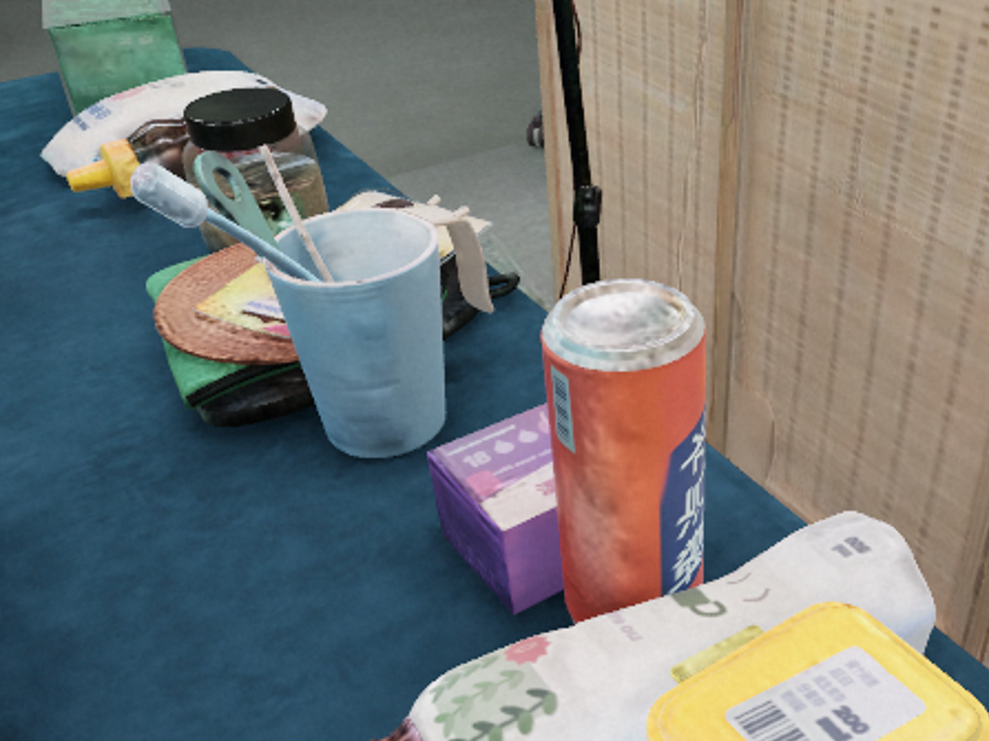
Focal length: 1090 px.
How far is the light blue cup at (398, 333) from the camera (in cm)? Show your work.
Actual size ~ 12.0 cm
Edges: (356, 208), (433, 437)
Apparent size = sqrt((433 - 356)**2 + (437 - 208)**2) = 242 px
Depth = focal length * actual size / apparent size = 1090 * 12.0 / 242 = 54.0 cm
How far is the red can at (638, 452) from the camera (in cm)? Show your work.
Actual size ~ 5.4 cm
Edges: (551, 452), (703, 452)
Apparent size = 703 - 551 = 152 px
Depth = focal length * actual size / apparent size = 1090 * 5.4 / 152 = 38.7 cm
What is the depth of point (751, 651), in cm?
34.2
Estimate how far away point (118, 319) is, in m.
0.67
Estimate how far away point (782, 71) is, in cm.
128.5
